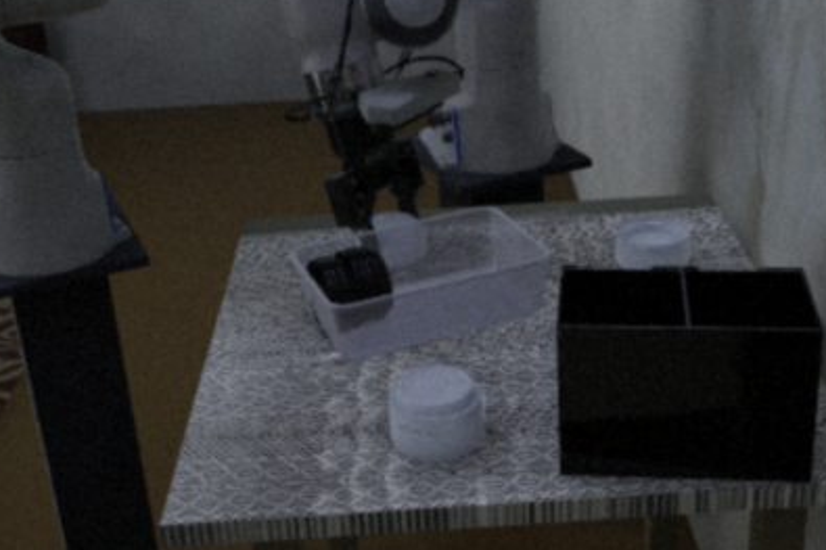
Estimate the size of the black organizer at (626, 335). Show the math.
True span ≈ 20.5 cm
Edge pixels: (558, 370), (819, 375)
Span in pixels = sqrt((819 - 558)^2 + (375 - 370)^2) = 261 px
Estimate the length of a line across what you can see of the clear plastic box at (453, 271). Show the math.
True span ≈ 25.6 cm
Edge pixels: (309, 308), (546, 248)
Span in pixels = sqrt((546 - 309)^2 + (308 - 248)^2) = 244 px
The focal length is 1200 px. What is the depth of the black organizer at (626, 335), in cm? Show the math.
Distance = focal length * true span / span in pixels = 1200 * 20.5 / 261 = 94.3 cm
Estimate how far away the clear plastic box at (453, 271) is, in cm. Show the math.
Distance = focal length * true span / span in pixels = 1200 * 25.6 / 244 = 125.9 cm
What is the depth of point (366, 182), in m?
1.370
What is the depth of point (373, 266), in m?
1.228
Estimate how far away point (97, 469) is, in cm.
156.0
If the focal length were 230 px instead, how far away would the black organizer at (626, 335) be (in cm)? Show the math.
Distance = focal length * true span / span in pixels = 230 * 20.5 / 261 = 18.1 cm
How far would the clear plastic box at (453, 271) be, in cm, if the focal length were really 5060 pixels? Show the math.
Distance = focal length * true span / span in pixels = 5060 * 25.6 / 244 = 530.9 cm
